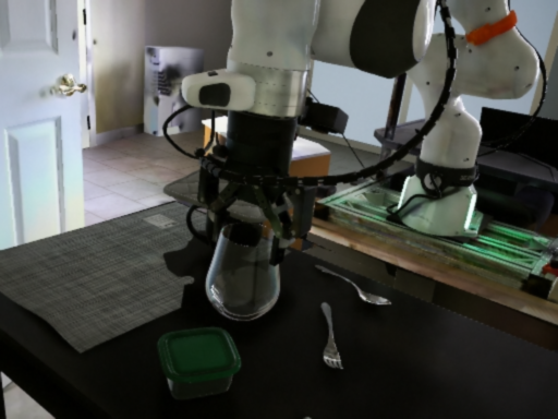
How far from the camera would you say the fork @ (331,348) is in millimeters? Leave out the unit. 692
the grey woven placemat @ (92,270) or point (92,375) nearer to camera point (92,375)
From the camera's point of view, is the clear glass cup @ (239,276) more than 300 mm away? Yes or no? Yes.
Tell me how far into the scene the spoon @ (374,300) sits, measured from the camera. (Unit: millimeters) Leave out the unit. 830
